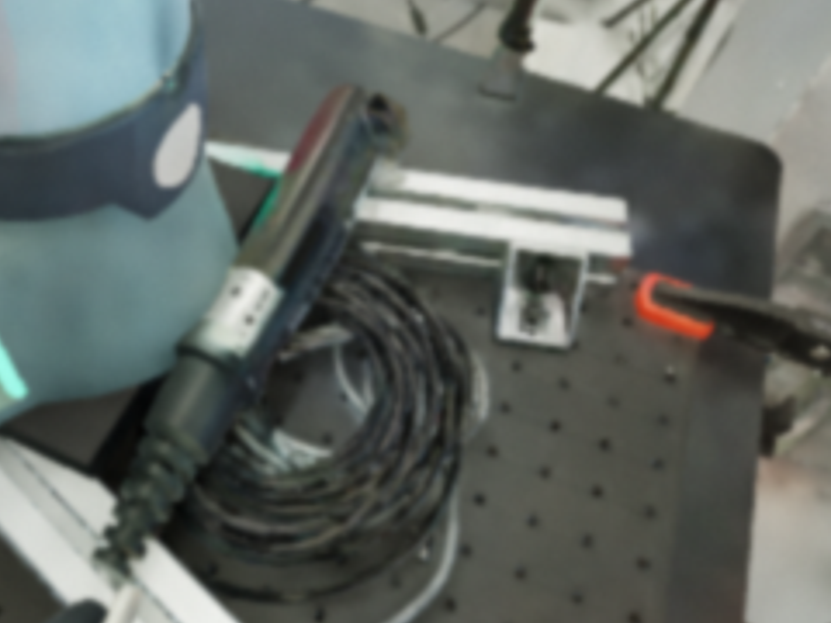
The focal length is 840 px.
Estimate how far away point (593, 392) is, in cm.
42.9
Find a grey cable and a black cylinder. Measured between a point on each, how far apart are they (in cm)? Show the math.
Grey cable: pixel (427, 597), depth: about 35.4 cm
Black cylinder: pixel (347, 115), depth: about 42.3 cm
Gap in the image plane: about 21.5 cm
Depth gap = 42.3 - 35.4 = 6.9 cm
Total distance = sqrt(gap in the image plane^2 + depth gap^2) = sqrt(21.5^2 + 6.9^2) = 22.6 cm
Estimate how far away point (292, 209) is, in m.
0.39
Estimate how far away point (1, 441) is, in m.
0.37
